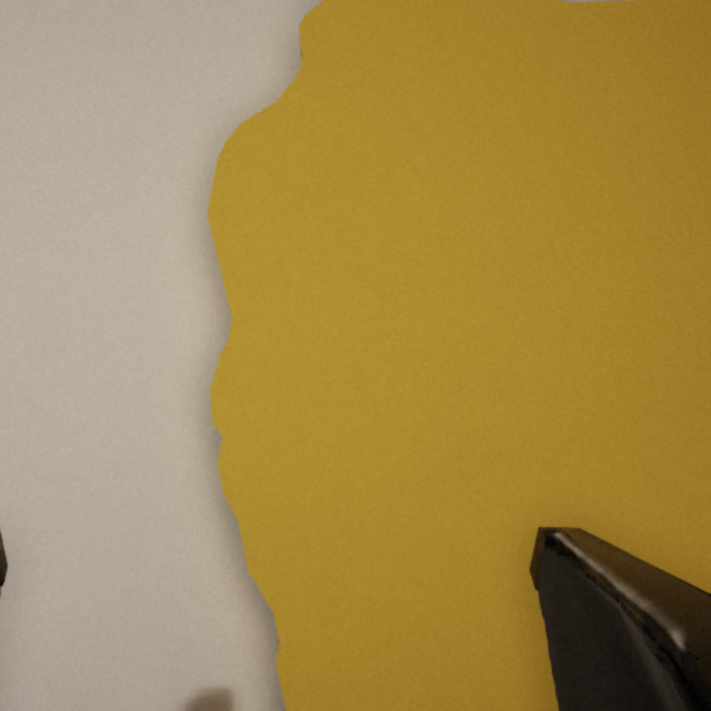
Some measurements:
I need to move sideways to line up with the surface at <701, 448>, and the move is 5.3 cm right.
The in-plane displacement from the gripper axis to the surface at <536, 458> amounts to 3.3 cm right and 1.0 cm down.
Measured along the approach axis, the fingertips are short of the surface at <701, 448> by 3.3 cm.
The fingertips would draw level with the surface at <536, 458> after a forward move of 3.2 cm.
